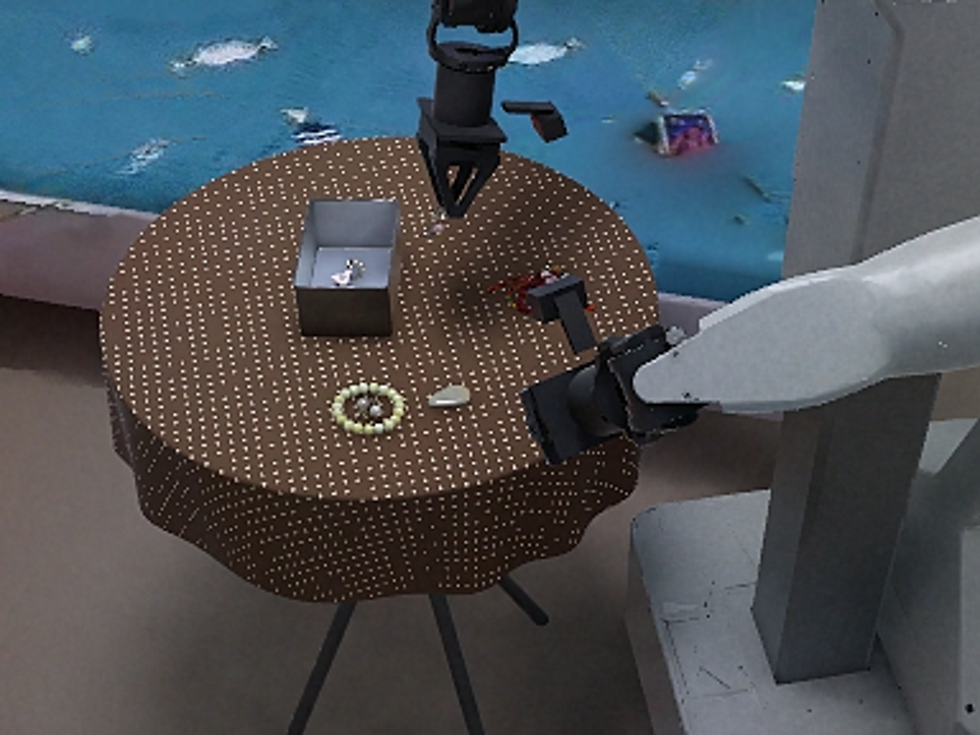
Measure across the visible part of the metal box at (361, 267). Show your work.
Real size ≈ 10.9 cm
Endpoints: (296, 267), (400, 267)
Apparent size = 400 − 296 = 104 px
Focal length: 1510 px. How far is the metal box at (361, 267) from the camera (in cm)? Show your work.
Distance = focal length × real size ÷ apparent size = 1510 × 10.9 ÷ 104 = 158.3 cm
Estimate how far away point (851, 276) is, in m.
1.06
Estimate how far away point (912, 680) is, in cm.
181.1
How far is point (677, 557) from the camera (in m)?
1.99
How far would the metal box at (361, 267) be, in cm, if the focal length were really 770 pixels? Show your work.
Distance = focal length × real size ÷ apparent size = 770 × 10.9 ÷ 104 = 80.7 cm
